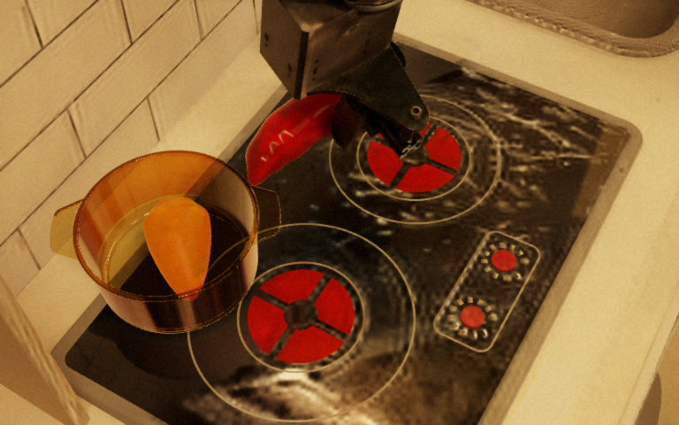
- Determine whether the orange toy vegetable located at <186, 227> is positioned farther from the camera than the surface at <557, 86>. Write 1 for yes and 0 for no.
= 0
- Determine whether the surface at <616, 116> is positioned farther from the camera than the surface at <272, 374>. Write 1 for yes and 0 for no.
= 1
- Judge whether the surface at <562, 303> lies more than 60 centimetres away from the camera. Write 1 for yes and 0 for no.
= 0
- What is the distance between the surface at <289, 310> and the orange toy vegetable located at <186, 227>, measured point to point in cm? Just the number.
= 6.3
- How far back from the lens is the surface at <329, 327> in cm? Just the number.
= 42.3
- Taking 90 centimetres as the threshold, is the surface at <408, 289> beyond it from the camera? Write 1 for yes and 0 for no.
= 0
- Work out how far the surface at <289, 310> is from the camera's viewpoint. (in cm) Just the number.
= 42.8
